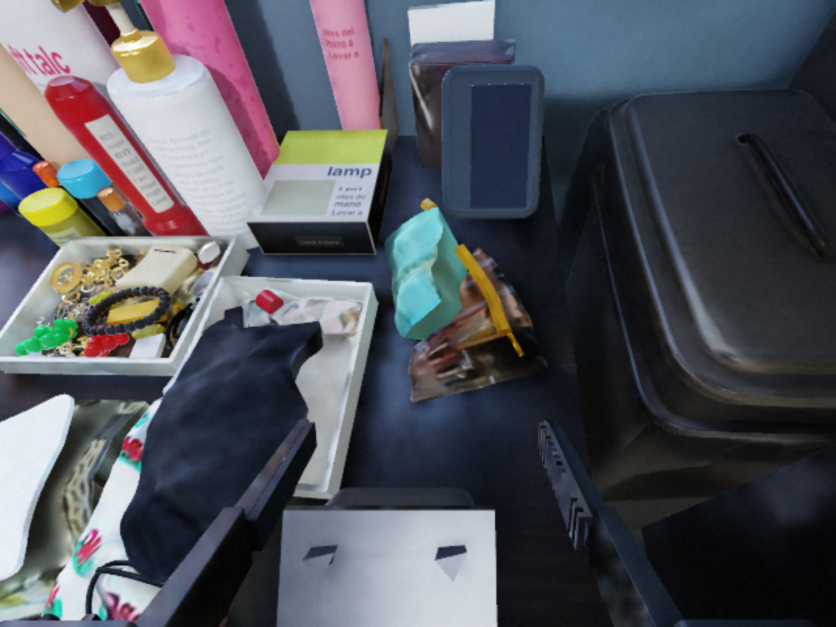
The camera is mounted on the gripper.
* **fingertips → the white pump bottle at (186, 141) (millimetres):** 306
* **fingertip distance (the lamp box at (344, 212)) (millimetres):** 270
* **the surface at (214, 408) left/right from fingers (millimetres; count right as positive):** -141
